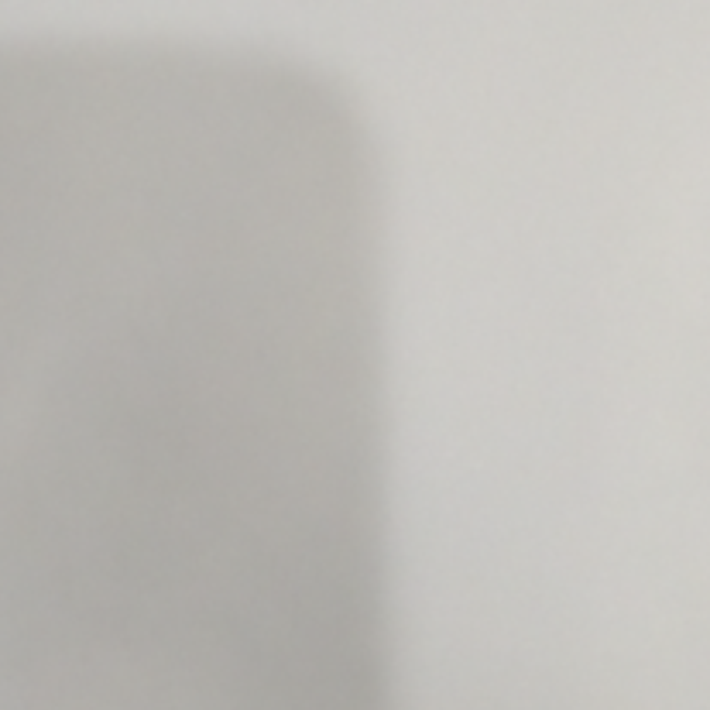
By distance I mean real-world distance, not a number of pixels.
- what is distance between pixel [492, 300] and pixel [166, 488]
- 20 mm
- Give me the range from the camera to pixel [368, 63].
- 99 mm
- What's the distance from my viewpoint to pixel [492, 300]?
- 99 mm
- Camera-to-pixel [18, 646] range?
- 96 mm
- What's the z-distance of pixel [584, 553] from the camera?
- 99 mm
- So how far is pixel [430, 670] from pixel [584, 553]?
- 11 mm
